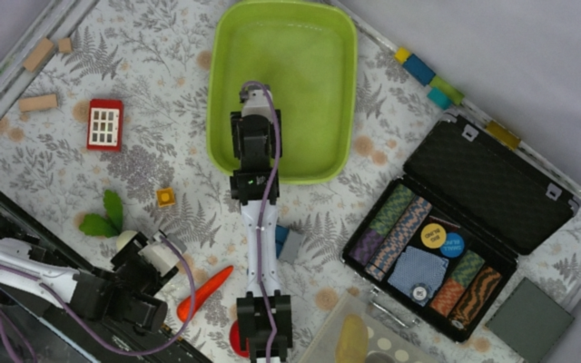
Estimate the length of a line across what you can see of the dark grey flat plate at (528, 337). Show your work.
Actual size ≈ 12.7 cm
Edge pixels: (504, 301), (554, 342)
Apparent size = √((554 - 504)² + (342 - 301)²) = 65 px
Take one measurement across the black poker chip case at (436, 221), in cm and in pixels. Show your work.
Actual size ≈ 30.6 cm
Edge pixels: (387, 184), (511, 278)
Apparent size = √((511 - 387)² + (278 - 184)²) = 156 px
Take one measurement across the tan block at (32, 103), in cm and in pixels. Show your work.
Actual size ≈ 7.8 cm
Edge pixels: (19, 106), (57, 100)
Apparent size = √((57 - 19)² + (106 - 100)²) = 38 px
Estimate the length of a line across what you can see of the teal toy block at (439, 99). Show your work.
Actual size ≈ 4.9 cm
Edge pixels: (430, 91), (448, 107)
Apparent size = √((448 - 430)² + (107 - 91)²) = 24 px
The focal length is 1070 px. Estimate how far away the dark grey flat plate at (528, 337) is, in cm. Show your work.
Depth = focal length · actual size / apparent size = 1070 · 12.7 / 65 = 209.1 cm
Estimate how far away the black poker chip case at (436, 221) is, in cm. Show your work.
Depth = focal length · actual size / apparent size = 1070 · 30.6 / 156 = 209.9 cm
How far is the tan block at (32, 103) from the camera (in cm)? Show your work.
Depth = focal length · actual size / apparent size = 1070 · 7.8 / 38 = 219.6 cm
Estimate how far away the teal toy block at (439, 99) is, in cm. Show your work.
Depth = focal length · actual size / apparent size = 1070 · 4.9 / 24 = 218.5 cm
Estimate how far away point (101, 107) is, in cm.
211.0
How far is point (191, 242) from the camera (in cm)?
212.2
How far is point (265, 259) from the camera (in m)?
1.802
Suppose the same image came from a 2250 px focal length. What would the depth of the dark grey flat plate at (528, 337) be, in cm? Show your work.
Depth = focal length · actual size / apparent size = 2250 · 12.7 / 65 = 439.6 cm
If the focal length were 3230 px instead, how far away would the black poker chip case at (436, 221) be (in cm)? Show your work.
Depth = focal length · actual size / apparent size = 3230 · 30.6 / 156 = 633.6 cm
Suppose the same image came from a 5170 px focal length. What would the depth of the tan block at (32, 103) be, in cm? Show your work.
Depth = focal length · actual size / apparent size = 5170 · 7.8 / 38 = 1061.2 cm
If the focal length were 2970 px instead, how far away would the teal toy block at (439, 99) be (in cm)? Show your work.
Depth = focal length · actual size / apparent size = 2970 · 4.9 / 24 = 606.4 cm
